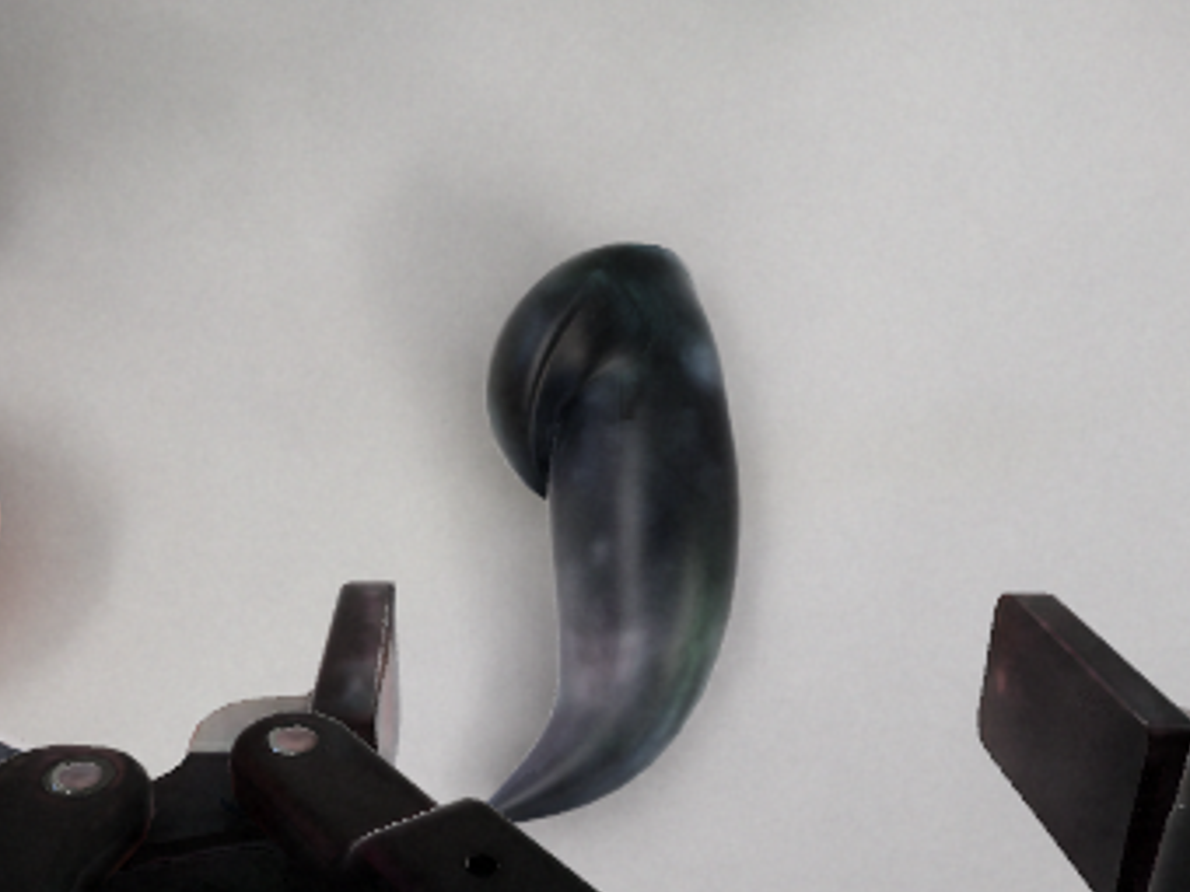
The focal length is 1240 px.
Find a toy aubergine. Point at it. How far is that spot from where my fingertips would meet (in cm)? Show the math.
Where the fingertips would meet: at (674, 623), depth ≈ 17.1 cm
Toy aubergine: at (610, 400), depth ≈ 25.1 cm
Forward = object depth - fingertip depth = 25.1 - 17.1 = 8.0 cm
Right of the fingertips ≈ -0.1 cm
Down from the fingertips ≈ -3.6 cm
Distance = √(forward² + right² + down²) = √(8.0² + (-0.1)² + (-3.6)²) = 8.8 cm
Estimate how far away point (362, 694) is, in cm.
12.8
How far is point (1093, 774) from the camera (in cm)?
13.4
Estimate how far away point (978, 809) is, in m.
0.293
